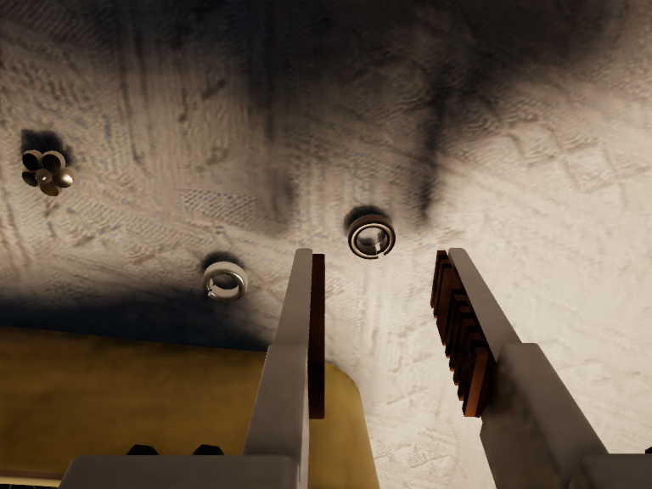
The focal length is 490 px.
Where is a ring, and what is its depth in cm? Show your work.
Pixel: (363, 223)
Edge pixels: (347, 237), (395, 237)
Apparent span = 395 − 347 = 48 px
Real span ≈ 1.3 cm
Distance from the camera = focal length × real span ÷ apparent span = 490 × 1.3 ÷ 48 = 13.3 cm
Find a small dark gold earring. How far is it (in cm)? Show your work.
Pixel: (51, 165)
Edge pixels: (22, 173), (73, 173)
Apparent span = 73 − 22 = 51 px
Real span ≈ 1.2 cm
Distance from the camera = focal length × real span ÷ apparent span = 490 × 1.2 ÷ 51 = 11.5 cm
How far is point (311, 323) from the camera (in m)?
0.10
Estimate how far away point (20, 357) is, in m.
0.15
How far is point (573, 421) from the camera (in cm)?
6.9
